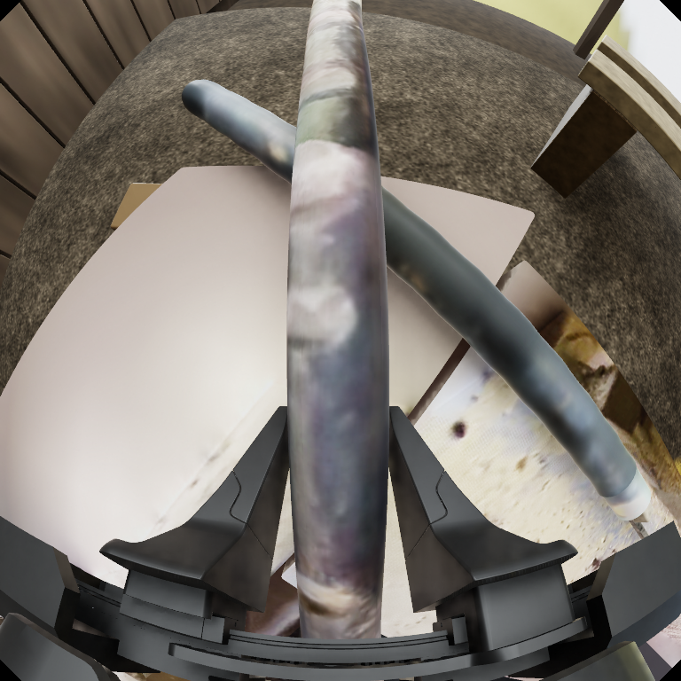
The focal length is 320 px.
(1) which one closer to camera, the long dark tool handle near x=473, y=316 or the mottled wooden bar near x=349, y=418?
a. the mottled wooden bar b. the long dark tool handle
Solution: a
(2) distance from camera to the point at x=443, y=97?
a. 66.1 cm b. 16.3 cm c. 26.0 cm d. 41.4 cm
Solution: a
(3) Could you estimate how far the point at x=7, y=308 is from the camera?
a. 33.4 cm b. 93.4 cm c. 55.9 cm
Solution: c
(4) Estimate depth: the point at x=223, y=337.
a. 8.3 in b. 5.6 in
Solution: a
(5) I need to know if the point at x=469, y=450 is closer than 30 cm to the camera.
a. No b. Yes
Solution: b
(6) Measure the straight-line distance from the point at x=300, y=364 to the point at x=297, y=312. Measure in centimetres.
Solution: 1.7 cm
